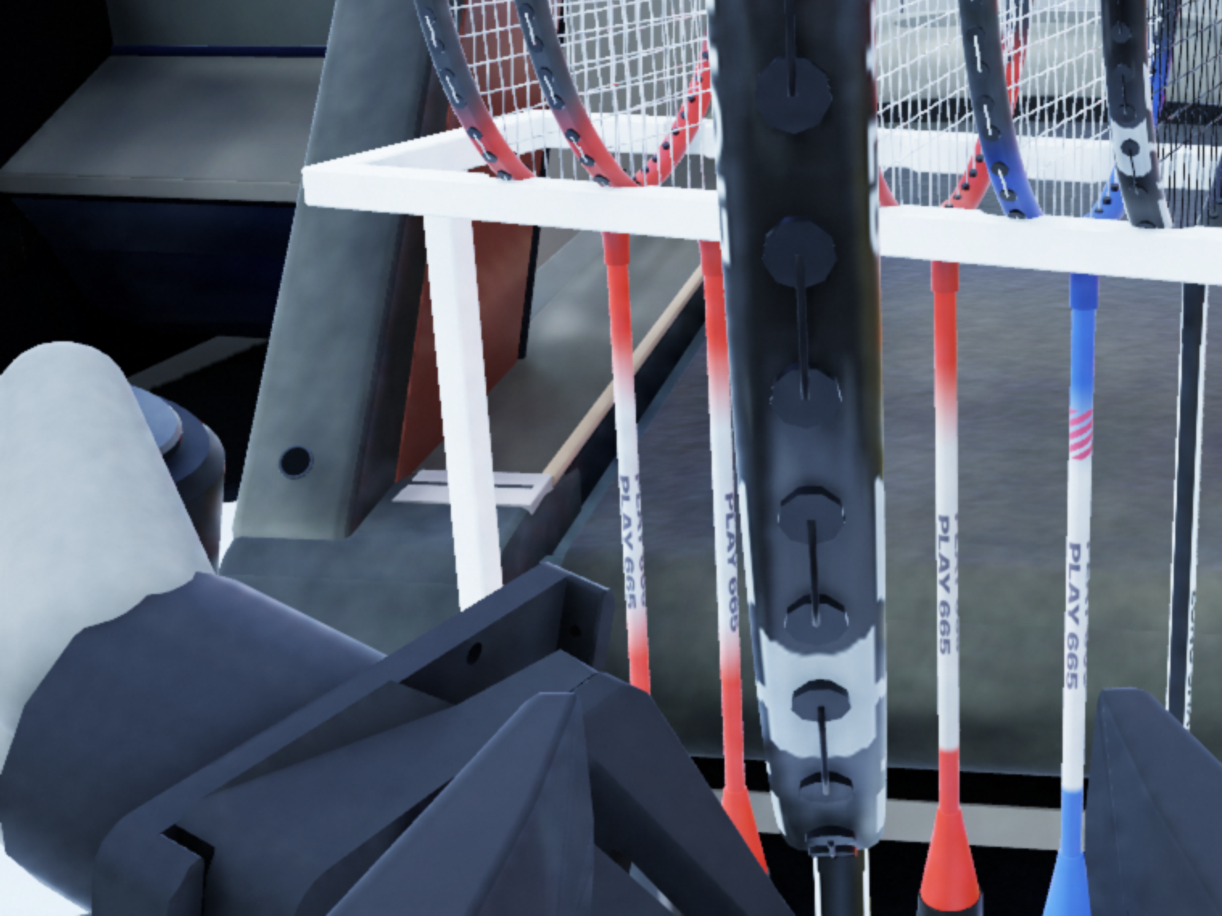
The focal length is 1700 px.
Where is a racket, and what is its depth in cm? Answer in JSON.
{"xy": [826, 794], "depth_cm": 14.4}
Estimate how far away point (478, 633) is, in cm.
27.4
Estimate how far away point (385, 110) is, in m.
1.084
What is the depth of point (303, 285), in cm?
104.6
